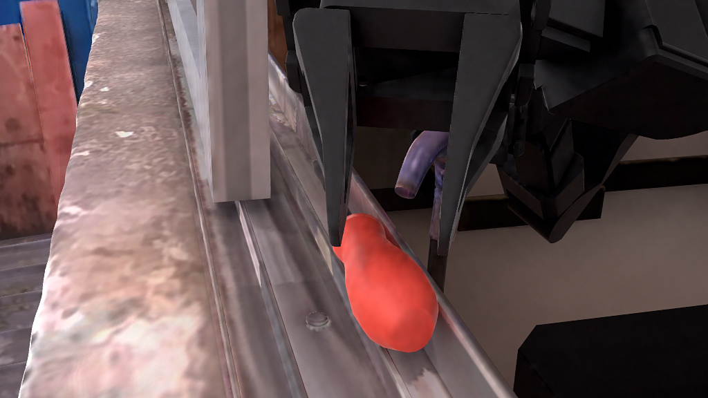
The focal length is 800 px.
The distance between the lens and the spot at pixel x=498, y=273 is 206 cm.
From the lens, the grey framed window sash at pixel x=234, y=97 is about 38 cm away.
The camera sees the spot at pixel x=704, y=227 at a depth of 236 cm.
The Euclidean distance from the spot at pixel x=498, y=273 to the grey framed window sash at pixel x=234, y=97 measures 175 cm.
